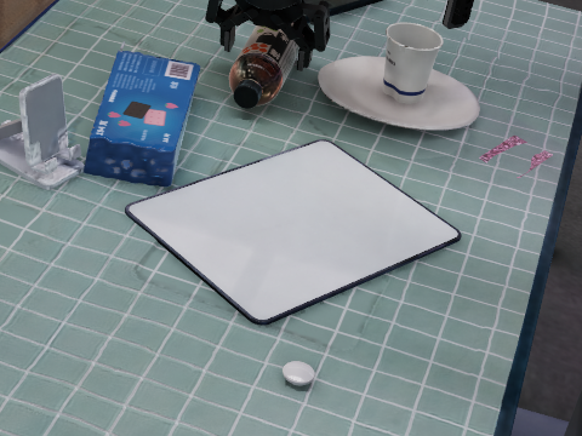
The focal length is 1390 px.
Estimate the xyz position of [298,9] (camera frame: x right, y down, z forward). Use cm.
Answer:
(0.9, -24.1, 159.7)

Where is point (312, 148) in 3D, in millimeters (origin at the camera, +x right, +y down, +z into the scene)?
(24, -80, 1582)

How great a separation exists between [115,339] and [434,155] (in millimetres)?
525

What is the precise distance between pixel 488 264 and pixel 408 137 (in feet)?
0.826

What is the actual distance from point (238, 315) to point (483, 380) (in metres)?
0.237

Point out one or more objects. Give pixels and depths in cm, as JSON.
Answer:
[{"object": "white plate", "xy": [439, 104], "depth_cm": 172.6}, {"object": "white paper cup", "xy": [412, 76], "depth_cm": 168.3}, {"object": "blue cookie box", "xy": [142, 82], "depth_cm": 155.3}, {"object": "whiteboard", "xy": [301, 253], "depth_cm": 140.7}, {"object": "white phone stand", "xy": [35, 150], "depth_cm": 143.2}, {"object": "pink patterned strip", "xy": [505, 145], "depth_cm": 166.7}]

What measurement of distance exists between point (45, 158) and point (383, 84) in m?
0.472

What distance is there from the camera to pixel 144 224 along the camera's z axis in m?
1.403

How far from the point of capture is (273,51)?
164.0 centimetres

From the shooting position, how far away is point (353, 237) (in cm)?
144.6

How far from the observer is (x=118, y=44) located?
171.7cm

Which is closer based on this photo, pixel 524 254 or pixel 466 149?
pixel 524 254

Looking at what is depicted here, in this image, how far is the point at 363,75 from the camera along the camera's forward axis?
175.6 centimetres

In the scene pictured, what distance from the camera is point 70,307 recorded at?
1.284 meters

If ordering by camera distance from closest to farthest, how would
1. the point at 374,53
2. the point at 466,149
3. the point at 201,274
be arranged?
the point at 201,274 < the point at 466,149 < the point at 374,53

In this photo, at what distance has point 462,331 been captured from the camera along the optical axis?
1.353 meters

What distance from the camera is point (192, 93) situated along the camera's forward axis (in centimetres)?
155.3

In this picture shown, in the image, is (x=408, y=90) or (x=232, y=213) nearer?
(x=232, y=213)
